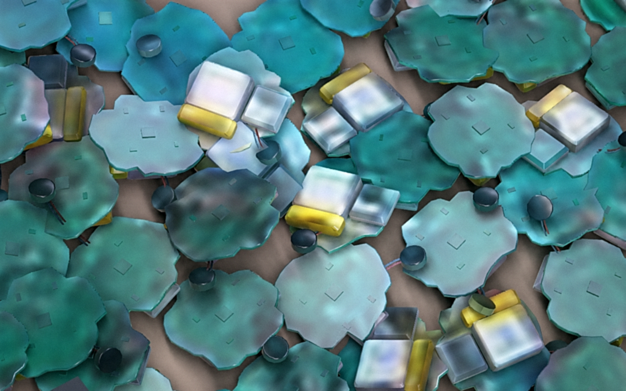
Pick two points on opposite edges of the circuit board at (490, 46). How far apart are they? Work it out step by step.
Actual span ~ 4.9 cm
Edge pixels: (385, 46), (590, 46)
Apparent span = 590 - 385 = 205 px
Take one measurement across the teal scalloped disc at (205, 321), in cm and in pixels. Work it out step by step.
Actual span ~ 2.6 cm
Edge pixels: (163, 327), (280, 311)
Apparent span = sqrt((280 - 163)**2 + (327 - 311)**2) = 118 px
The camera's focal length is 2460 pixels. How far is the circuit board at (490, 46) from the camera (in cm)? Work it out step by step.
Depth = focal length * actual span / apparent span = 2460 * 4.9 / 205 = 58.8 cm
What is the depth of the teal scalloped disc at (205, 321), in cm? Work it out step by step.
Depth = focal length * actual span / apparent span = 2460 * 2.6 / 118 = 54.2 cm
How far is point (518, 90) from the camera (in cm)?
58.2
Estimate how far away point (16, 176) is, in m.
0.56
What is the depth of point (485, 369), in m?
0.54
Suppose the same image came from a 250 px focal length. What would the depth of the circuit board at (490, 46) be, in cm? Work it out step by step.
Depth = focal length * actual span / apparent span = 250 * 4.9 / 205 = 6.0 cm
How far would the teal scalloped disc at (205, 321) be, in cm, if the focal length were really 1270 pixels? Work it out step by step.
Depth = focal length * actual span / apparent span = 1270 * 2.6 / 118 = 28.0 cm
